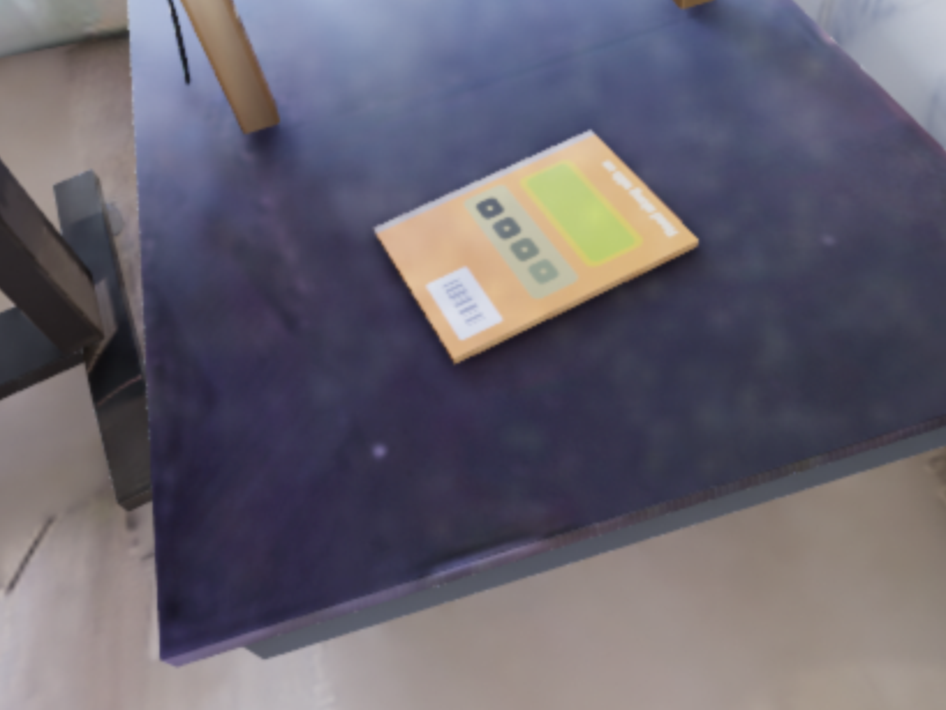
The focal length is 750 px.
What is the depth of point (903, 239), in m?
0.514
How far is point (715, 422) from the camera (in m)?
0.461
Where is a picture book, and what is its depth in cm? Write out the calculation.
Location: (477, 253)
Opposite edges: (414, 296), (644, 185)
Span in the image = sqrt((644 - 414)^2 + (296 - 185)^2) = 255 px
Actual span ≈ 19.4 cm
Depth = focal length * actual span / span in the image = 750 * 19.4 / 255 = 57.1 cm
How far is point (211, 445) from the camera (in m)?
0.505
